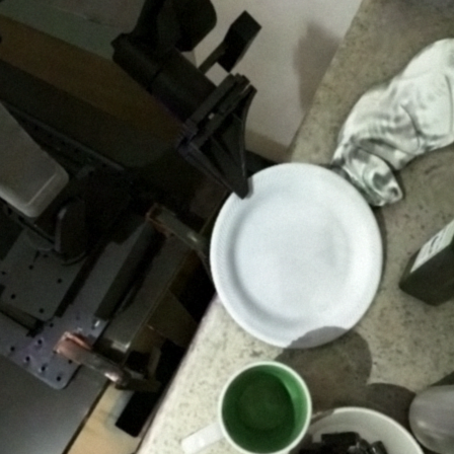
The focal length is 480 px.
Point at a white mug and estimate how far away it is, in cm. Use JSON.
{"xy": [274, 412], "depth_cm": 56.0}
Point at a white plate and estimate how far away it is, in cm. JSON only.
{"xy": [304, 255], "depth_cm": 59.6}
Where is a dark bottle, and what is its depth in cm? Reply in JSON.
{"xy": [446, 265], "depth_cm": 47.6}
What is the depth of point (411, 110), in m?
0.644
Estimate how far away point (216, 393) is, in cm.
57.3
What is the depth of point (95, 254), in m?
0.622
